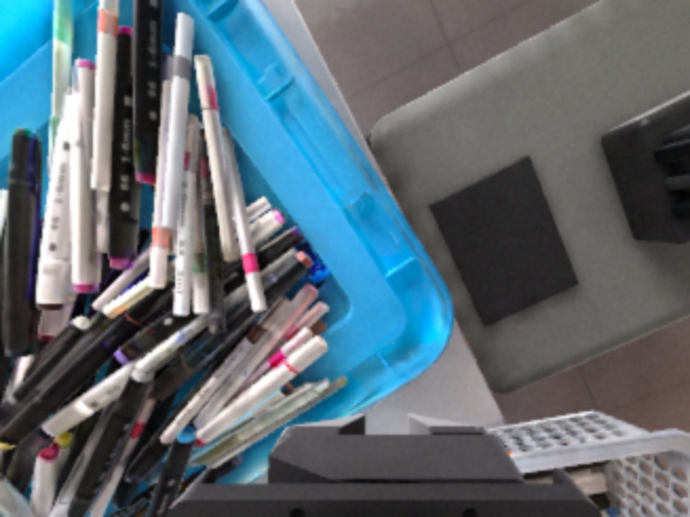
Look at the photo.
What is the distance between the camera and the white marker near (214, 125)? Measure in cm. Return JSON.
=> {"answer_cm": 25.3}
Which sits further from the lens, the spot at pixel (638, 283) or the black marker near (146, 17)? Return JSON.
=> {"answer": "spot at pixel (638, 283)"}
Of the two, the spot at pixel (184, 174) and the spot at pixel (650, 313), which one is farther back? Return JSON.
=> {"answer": "spot at pixel (650, 313)"}
is the spot at pixel (47, 15) closer than 39 cm to the camera
Return JSON.
=> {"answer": true}
Checking: how far is the spot at pixel (269, 250) from my camera right now? Measure in cm. Return JSON.
=> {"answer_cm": 26.0}
How far into the scene is the spot at pixel (319, 228), counting from the camera? Measure in cm. Return JSON.
=> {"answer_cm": 26.4}
Not the pixel distance, the real one: how far is the black marker near (146, 17) from the white marker near (214, 125)? Measure in cm. Return JSON.
=> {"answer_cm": 7.0}
